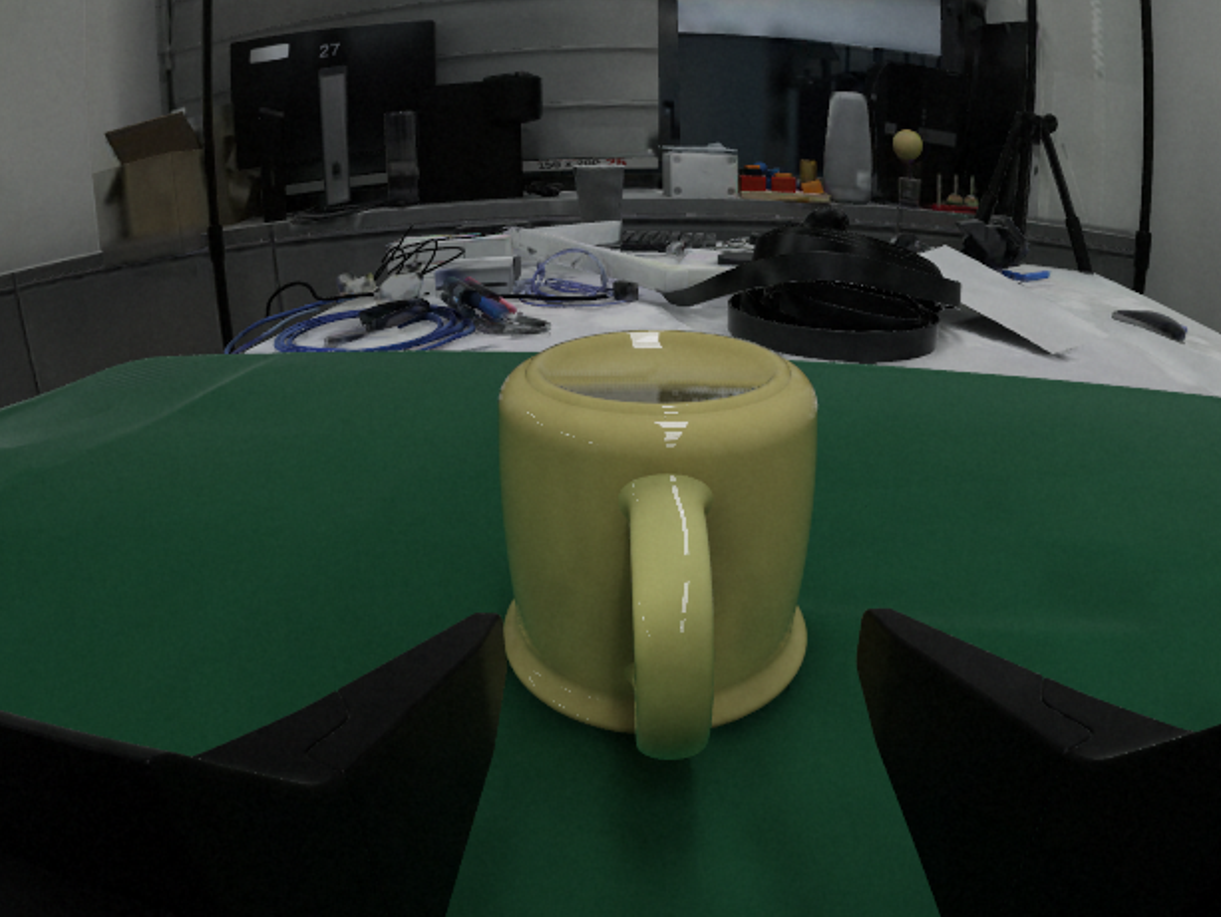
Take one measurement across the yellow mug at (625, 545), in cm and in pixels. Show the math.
Physical size ~ 7.9 cm
Opposite edges: (505, 545), (806, 545)
Size in the image = 806 - 505 = 301 px
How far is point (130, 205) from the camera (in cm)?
131.7
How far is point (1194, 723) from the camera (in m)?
0.165
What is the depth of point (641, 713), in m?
0.140
